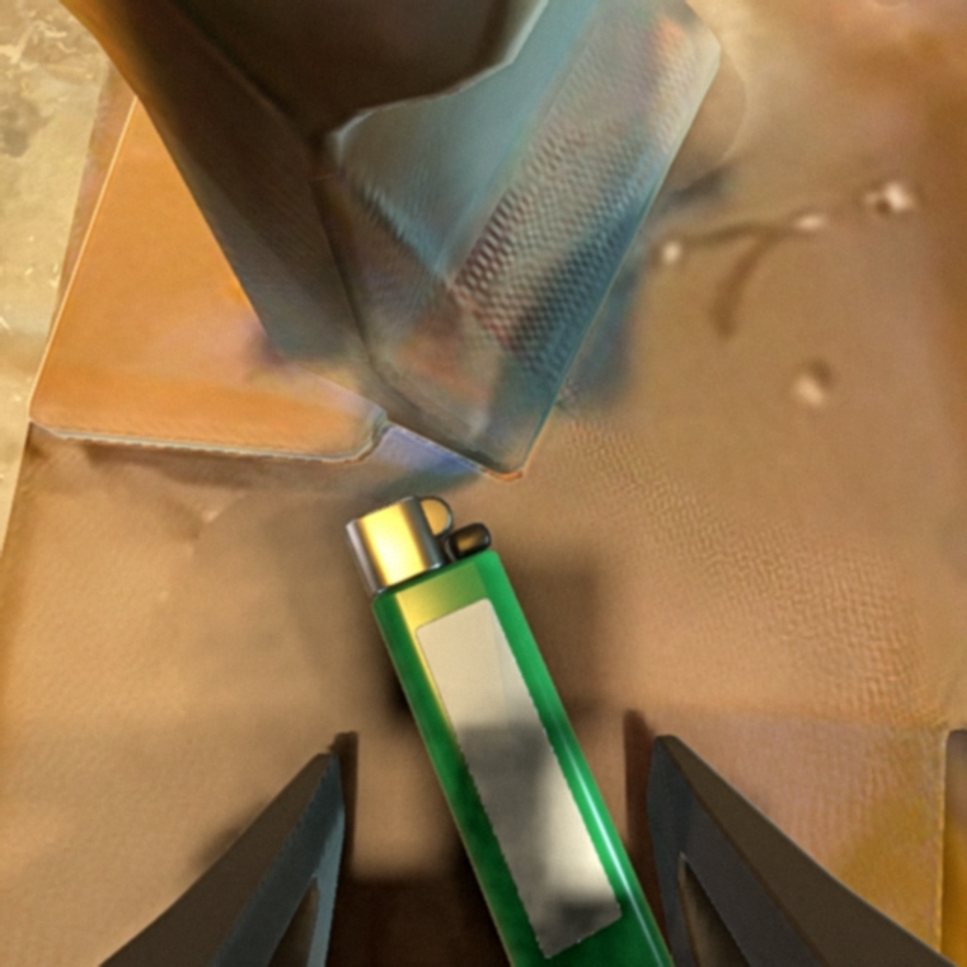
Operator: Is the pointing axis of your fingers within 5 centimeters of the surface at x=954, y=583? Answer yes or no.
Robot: no
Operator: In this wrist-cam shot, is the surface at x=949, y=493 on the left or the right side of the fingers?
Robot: right
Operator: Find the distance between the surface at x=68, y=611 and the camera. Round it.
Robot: 11 centimeters
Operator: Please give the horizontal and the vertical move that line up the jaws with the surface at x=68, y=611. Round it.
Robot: left by 7 centimeters, up by 1 centimeter
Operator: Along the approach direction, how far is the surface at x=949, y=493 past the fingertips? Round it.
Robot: 5 centimeters
